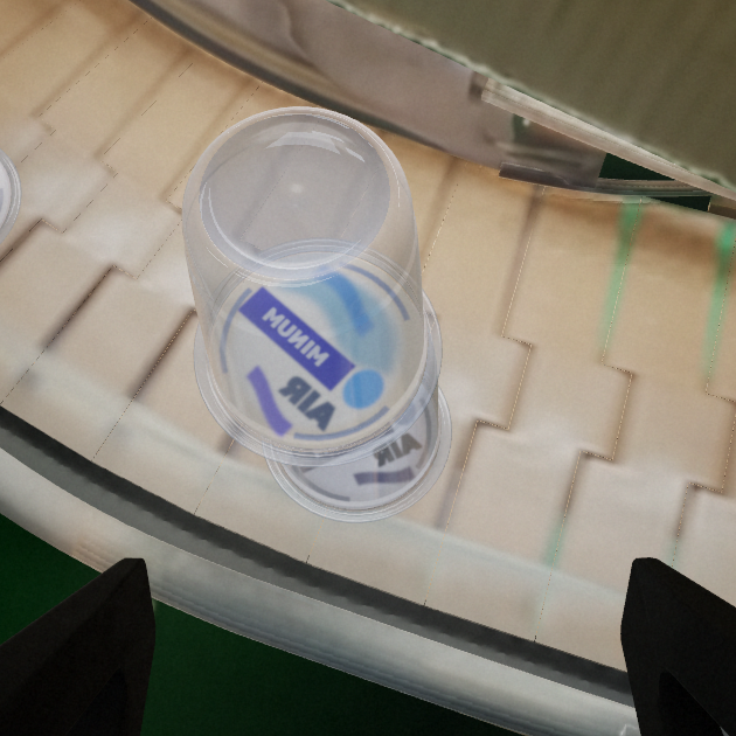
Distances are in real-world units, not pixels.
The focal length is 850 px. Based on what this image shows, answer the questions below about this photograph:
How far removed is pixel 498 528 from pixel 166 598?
11.7 centimetres

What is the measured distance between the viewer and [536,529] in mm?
293

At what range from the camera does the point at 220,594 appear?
0.774 ft

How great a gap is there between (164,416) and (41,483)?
6.6 cm

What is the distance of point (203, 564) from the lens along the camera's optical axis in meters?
0.242

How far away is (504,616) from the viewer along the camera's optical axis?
0.282m

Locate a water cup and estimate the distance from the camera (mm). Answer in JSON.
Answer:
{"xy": [332, 234], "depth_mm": 163}

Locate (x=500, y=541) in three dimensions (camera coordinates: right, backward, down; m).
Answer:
(0.046, -0.291, 0.060)

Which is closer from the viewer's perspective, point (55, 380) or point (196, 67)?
point (55, 380)

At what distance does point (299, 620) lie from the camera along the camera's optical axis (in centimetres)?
23.4

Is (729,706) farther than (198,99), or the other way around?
(198,99)

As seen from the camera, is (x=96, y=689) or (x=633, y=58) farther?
(x=633, y=58)

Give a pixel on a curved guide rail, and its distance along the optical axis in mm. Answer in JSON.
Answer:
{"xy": [200, 592], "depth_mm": 236}

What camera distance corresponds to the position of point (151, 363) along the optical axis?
1.036 feet

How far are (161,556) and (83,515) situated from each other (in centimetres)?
2.6

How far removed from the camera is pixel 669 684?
0.103 metres

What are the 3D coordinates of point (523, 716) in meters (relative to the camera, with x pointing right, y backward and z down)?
(0.041, -0.224, 0.093)

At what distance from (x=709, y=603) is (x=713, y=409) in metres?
0.231

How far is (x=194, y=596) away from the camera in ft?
0.771
